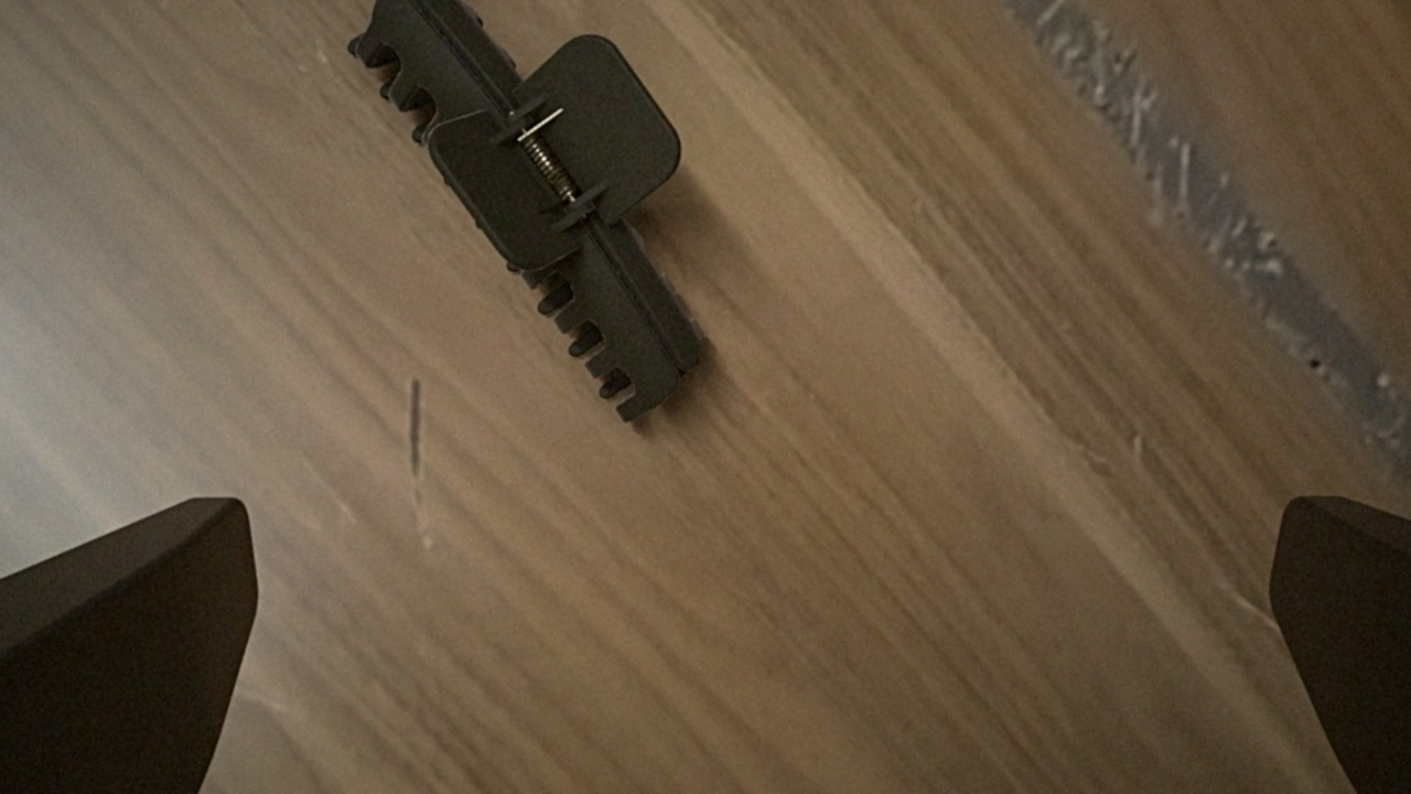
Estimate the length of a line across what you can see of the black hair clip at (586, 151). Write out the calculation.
Real size ≈ 4.4 cm
Edges: (481, 229), (656, 101)
Size in pixels = √((656 − 481)² + (229 − 101)²) = 217 px
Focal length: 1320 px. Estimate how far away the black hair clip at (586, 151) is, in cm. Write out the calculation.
Distance from the camera = focal length × real size / size in pixels = 1320 × 4.4 / 217 = 26.8 cm
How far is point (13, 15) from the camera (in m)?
0.29
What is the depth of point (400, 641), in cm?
29.6
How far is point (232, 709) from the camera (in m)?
0.29
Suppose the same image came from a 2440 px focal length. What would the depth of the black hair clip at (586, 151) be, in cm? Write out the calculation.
Distance from the camera = focal length × real size / size in pixels = 2440 × 4.4 / 217 = 49.5 cm
